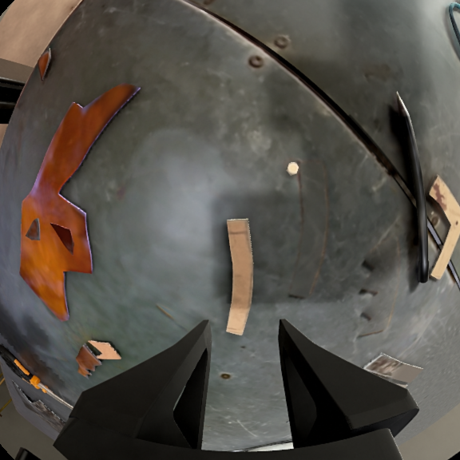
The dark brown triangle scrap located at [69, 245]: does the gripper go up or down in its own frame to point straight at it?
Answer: It's up in the gripper's frame.
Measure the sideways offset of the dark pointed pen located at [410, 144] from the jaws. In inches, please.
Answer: Roughly 4.1 in right.
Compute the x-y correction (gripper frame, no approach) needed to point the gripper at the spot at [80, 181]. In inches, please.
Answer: It's 4.4 in left and 3.0 in up in the gripper's frame.
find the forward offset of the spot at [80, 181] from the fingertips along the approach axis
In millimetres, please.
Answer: Around 42 mm to go.
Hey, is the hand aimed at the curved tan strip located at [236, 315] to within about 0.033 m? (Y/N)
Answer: Y
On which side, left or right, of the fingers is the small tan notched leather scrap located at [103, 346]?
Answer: Left, as far as I can tell.
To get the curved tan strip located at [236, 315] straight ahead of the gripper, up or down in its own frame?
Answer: Shift down.
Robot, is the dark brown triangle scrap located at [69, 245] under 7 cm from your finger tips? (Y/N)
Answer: N
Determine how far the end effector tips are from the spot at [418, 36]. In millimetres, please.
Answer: Approximately 232 mm.
